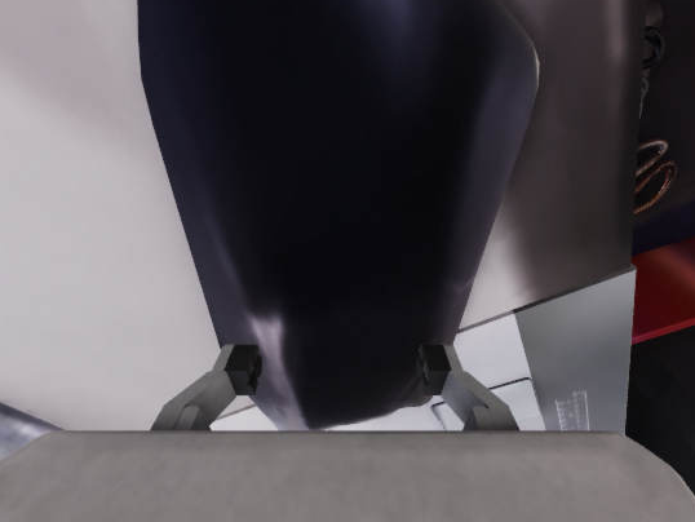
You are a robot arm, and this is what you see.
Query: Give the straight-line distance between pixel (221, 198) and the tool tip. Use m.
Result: 0.084
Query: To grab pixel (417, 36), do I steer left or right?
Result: right
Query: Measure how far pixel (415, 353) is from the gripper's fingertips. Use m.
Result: 0.068
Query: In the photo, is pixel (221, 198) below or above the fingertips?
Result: above
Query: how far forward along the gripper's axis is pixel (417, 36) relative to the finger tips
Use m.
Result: 0.026
